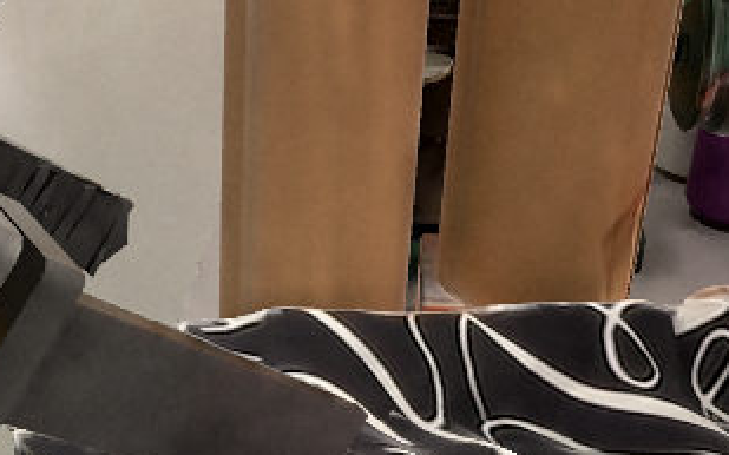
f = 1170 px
<question>Check whether the surface at (x=560, y=383) lies at a greater depth than the surface at (x=156, y=420). True or false?</question>
<answer>true</answer>
<question>need distance the surface at (x=501, y=321) to the surface at (x=560, y=383)
Report lengths in millimetres.</question>
<answer>Looks like 27 millimeters.</answer>
<question>The surface at (x=156, y=420) is how far from the surface at (x=378, y=394)? Report lengths in millimetres.</question>
<answer>206 millimeters or so.</answer>
<question>Camera distance of the surface at (x=378, y=394)? Report lengths in millimetres.</question>
<answer>Somewhere near 385 millimeters.</answer>
